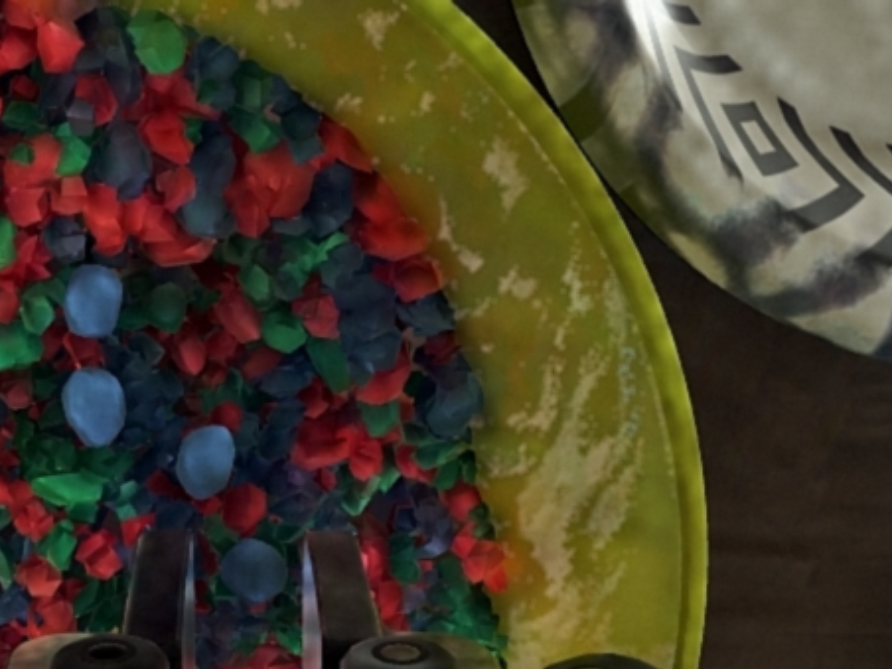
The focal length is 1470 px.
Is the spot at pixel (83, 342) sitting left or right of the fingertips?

Left.

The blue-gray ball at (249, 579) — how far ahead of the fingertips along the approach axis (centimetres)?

0.5 centimetres.

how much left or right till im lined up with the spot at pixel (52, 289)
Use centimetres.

2.5 centimetres to the left.

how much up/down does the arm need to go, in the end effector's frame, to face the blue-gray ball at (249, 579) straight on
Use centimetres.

0.2 centimetres up.

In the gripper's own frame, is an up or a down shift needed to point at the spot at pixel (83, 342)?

Up.

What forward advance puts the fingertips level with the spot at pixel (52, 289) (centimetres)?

0.7 centimetres.

